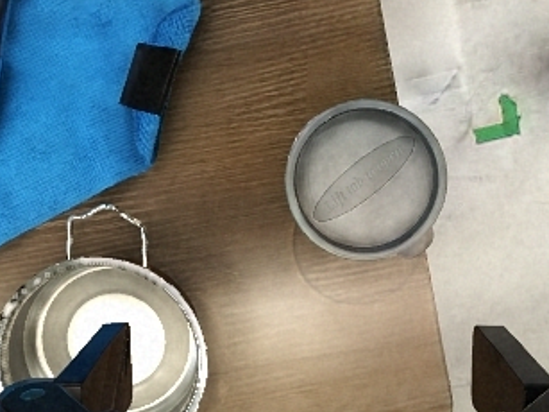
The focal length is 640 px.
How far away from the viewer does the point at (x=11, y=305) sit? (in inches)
11.7
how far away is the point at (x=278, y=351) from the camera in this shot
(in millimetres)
330
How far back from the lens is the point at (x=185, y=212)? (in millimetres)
321
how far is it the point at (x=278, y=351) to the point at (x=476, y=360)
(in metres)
0.181
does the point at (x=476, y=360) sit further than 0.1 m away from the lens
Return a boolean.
true
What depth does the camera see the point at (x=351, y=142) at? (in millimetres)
265
